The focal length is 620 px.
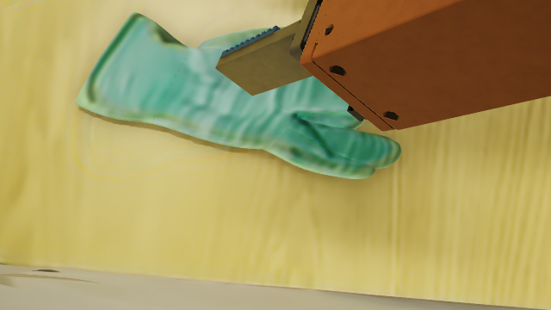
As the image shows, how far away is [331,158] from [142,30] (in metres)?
0.133

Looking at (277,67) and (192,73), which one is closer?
(277,67)

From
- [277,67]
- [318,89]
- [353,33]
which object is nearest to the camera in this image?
[353,33]

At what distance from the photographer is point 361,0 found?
190mm

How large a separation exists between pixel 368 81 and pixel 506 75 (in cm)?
4.2

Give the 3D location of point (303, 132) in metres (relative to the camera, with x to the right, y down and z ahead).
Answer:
(0.016, -0.013, 0.358)

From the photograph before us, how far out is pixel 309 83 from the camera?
0.355 m

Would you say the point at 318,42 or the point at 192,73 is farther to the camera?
the point at 192,73

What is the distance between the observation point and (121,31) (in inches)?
14.28

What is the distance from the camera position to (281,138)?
35.7 centimetres

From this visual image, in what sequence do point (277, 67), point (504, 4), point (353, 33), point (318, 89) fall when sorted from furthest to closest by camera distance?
point (318, 89), point (277, 67), point (353, 33), point (504, 4)

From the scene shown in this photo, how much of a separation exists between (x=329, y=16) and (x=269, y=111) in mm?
159

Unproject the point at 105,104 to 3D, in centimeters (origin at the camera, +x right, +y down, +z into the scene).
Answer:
(-9.8, -2.9, 36.0)

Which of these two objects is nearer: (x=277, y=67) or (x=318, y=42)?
(x=318, y=42)

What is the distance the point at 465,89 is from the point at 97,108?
0.240 m

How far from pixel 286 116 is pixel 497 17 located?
0.210m

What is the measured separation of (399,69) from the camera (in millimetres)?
184

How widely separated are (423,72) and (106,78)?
22.8 centimetres

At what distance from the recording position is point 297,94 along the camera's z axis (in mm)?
354

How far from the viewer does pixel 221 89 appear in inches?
14.09

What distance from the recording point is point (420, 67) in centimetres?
18.0

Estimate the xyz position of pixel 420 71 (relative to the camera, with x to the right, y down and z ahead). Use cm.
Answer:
(4.2, -2.5, 18.2)

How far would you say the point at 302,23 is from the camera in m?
0.220
